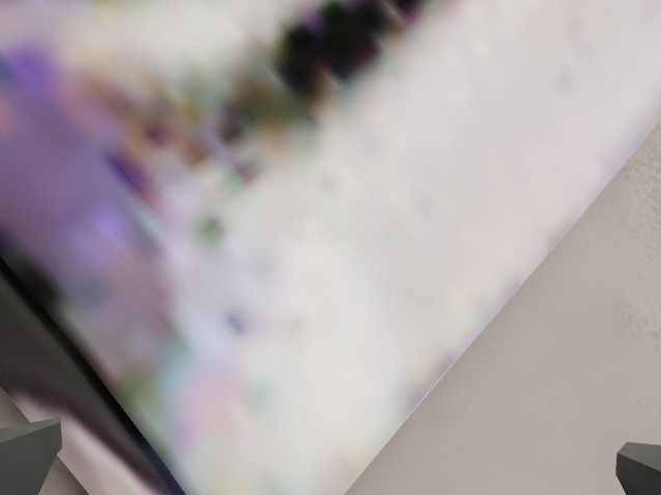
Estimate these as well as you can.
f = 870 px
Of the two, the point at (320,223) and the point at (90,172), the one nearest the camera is the point at (90,172).
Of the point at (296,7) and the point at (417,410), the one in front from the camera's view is the point at (296,7).
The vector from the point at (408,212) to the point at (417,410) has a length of 3 inches.
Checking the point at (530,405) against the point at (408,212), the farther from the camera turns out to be the point at (530,405).
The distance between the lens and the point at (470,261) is 7 inches.
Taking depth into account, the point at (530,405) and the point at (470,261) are 3 inches apart.
